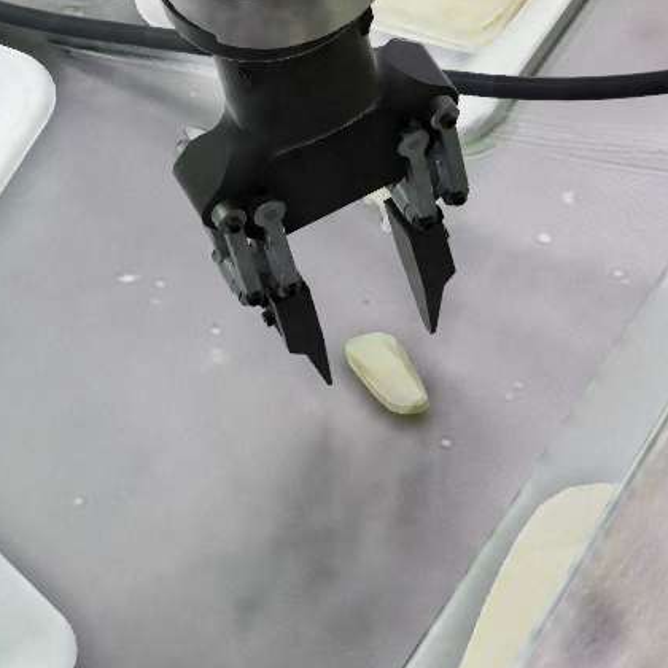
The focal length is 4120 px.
Q1. Camera-to-black power cord at (x=532, y=85) range?
A: 2.3 m
B: 1.4 m
A1. B

Q2. I want the one farther from the camera, the surface at (x=337, y=481) or the surface at (x=522, y=609).
A: the surface at (x=337, y=481)
B: the surface at (x=522, y=609)
A2. A

Q3. how far between the surface at (x=422, y=323) and the black power cord at (x=532, y=85)
A: 0.1 m
B: 0.2 m
A3. A

